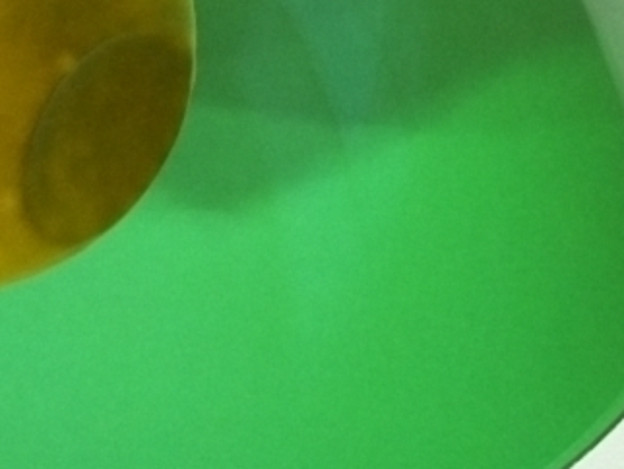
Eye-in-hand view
Where along the depth axis is point (x=126, y=33), counting from the camera?
Approximately 15.3 centimetres.
Where along the depth axis is point (x=163, y=14), counting from the camera?
Approximately 15.7 centimetres.
Where along the depth axis is point (x=88, y=218), counting from the camera?
Approximately 16.5 centimetres.
Where along the depth axis is point (x=123, y=76), counting from the camera?
Approximately 16.1 centimetres.
